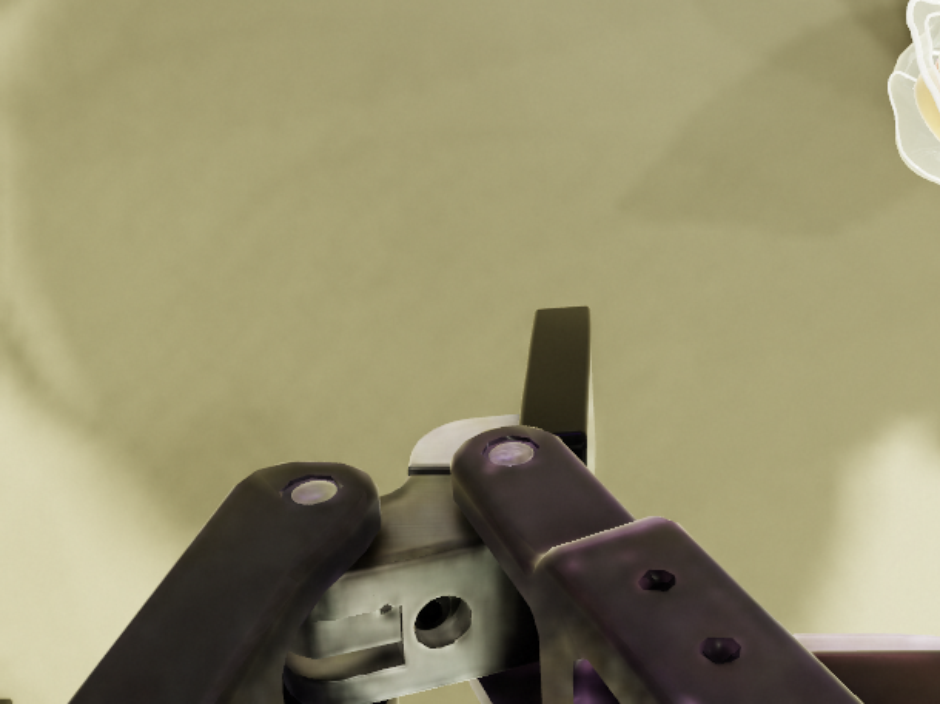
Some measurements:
gripper-frame up/down to point (71, 613) = down by 10.3 cm
point (71, 613) lateral side relative to the gripper = left
remaining gripper advance to point (71, 613) = 7.5 cm
point (26, 355) gripper-relative location = left by 15.2 cm, down by 3.8 cm, forward by 7.7 cm
